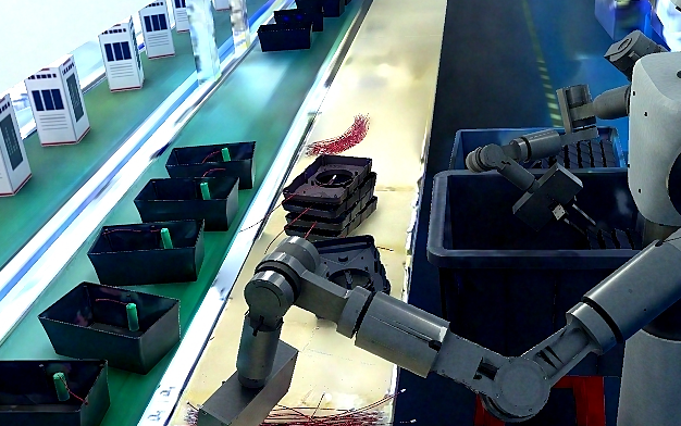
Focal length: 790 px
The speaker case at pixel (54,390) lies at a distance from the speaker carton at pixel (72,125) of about 1.57 m.
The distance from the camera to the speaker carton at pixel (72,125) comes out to 2.89 m.
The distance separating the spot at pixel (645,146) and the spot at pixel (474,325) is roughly 0.81 m.
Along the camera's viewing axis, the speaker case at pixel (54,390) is 1.53 m out.
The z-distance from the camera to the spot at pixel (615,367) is 2.01 m.
